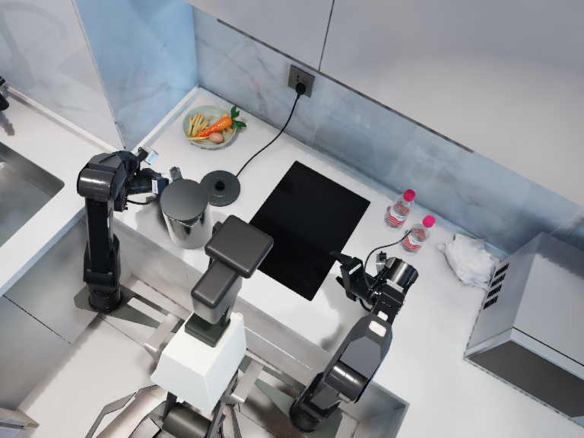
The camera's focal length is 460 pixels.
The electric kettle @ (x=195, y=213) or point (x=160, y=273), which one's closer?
the electric kettle @ (x=195, y=213)
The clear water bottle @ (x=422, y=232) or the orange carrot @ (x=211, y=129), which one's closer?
the clear water bottle
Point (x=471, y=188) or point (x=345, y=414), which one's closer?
point (x=471, y=188)
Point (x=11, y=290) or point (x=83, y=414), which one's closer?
point (x=11, y=290)
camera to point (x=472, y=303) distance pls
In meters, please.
around 1.48m
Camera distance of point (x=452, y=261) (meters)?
around 1.51m
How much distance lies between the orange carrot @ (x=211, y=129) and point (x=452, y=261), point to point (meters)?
around 0.95m
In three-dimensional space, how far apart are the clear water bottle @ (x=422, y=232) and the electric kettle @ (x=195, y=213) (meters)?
around 0.68m
